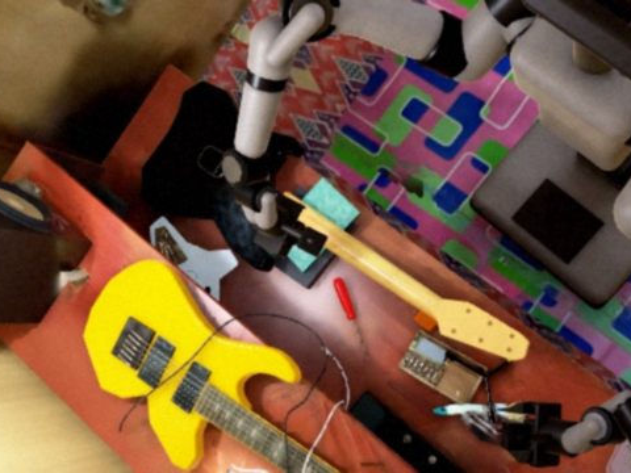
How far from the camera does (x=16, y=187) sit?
1.443m

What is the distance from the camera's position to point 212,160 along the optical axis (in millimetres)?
1642

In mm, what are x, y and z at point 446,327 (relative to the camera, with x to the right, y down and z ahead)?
(244, 171, 1390)

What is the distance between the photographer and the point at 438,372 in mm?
1492

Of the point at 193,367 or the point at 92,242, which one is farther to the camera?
the point at 92,242

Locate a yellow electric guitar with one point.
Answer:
(125,358)

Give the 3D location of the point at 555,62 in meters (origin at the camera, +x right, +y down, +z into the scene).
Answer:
(0.316, -0.229, 0.980)

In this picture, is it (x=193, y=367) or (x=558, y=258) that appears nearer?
(x=193, y=367)

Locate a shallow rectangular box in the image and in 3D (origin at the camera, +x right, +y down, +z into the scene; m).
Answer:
[459, 389], at (0.287, 0.305, 1.484)

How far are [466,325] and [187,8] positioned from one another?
154.6cm

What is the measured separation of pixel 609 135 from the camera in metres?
0.968

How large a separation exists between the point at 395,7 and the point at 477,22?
4.79 inches

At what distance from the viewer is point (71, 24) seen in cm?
207.5

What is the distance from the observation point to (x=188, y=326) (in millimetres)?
1348

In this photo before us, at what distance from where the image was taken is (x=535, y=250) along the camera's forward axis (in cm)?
208.0

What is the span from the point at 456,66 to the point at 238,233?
64.4 cm

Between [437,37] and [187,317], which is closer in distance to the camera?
[437,37]

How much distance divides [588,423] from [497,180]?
1106mm

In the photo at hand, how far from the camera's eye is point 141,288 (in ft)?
4.575

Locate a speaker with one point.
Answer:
(9, 235)
